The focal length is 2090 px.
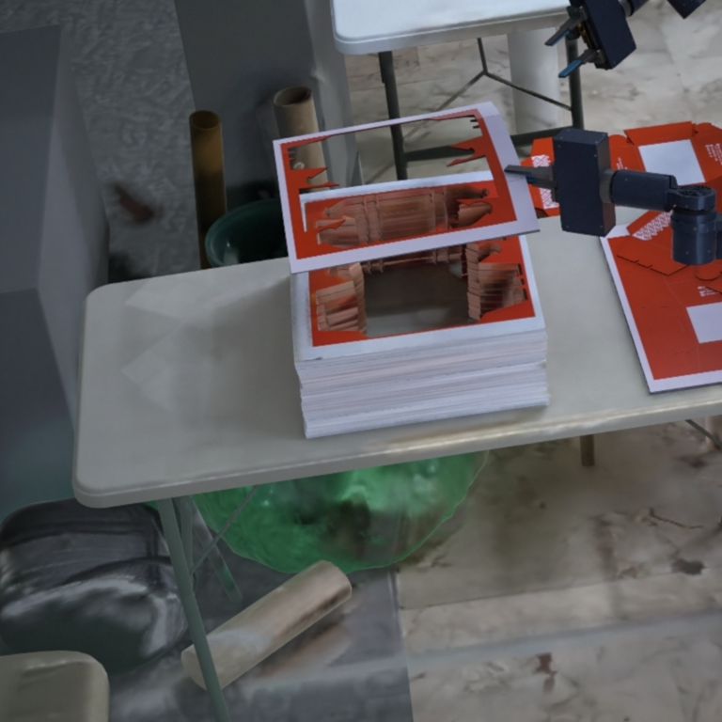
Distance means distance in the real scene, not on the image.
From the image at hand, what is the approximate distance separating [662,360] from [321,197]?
66.1 cm

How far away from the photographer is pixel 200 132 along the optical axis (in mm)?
4559

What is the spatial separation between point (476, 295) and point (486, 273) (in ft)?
0.34

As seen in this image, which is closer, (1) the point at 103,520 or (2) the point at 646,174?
(2) the point at 646,174

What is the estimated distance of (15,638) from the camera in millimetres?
3877

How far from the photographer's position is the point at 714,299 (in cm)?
344.2

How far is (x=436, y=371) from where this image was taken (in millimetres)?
3230

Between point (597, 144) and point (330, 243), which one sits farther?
point (330, 243)

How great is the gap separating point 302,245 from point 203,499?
1.01 m

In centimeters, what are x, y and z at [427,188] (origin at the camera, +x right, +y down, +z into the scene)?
(11.3, -29.3, 355.9)

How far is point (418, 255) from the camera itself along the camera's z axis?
363.7cm

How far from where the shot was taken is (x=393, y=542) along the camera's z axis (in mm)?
4099

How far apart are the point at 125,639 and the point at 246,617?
0.23 metres

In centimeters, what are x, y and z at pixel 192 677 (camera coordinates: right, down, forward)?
(-31.6, 59.3, 392.7)

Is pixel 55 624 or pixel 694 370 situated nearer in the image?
pixel 694 370

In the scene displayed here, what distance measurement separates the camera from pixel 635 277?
11.553 ft

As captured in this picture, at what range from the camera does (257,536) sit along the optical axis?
403.3cm
